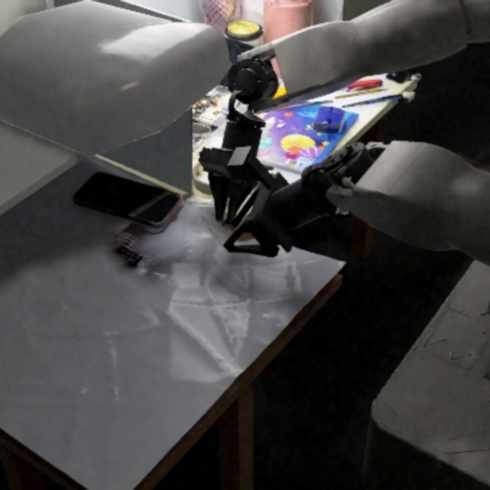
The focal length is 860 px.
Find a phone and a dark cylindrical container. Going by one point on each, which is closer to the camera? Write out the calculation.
Phone: pixel (135, 207), depth ≈ 134.9 cm
Dark cylindrical container: pixel (237, 27), depth ≈ 165.8 cm
Comparison: 134.9 < 165.8
Answer: phone
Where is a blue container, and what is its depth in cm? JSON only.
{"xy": [324, 119], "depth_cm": 152.2}
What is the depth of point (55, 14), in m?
1.217
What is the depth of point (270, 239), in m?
1.146
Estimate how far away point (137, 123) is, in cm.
111.8
